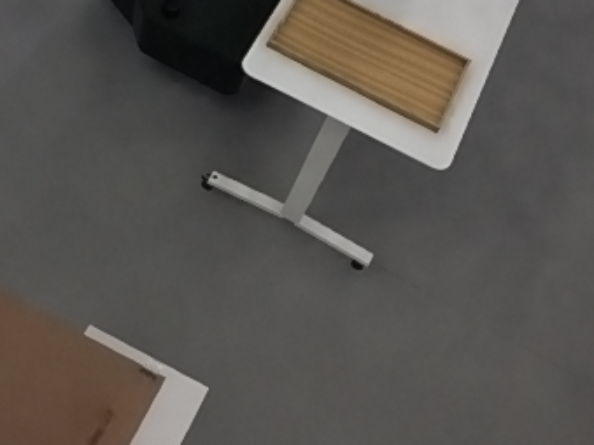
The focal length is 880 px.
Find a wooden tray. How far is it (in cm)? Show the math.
Pixel: (321, 16)
Opposite edges: (289, 13), (451, 94)
Size in pixels = sqrt((451 - 289)^2 + (94 - 13)^2) = 181 px
Actual size: about 48.6 cm
Depth = focal length * actual size / size in pixels = 880 * 48.6 / 181 = 236.3 cm
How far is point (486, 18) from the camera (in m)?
2.491
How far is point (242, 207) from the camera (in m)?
2.968
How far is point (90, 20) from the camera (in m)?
3.263
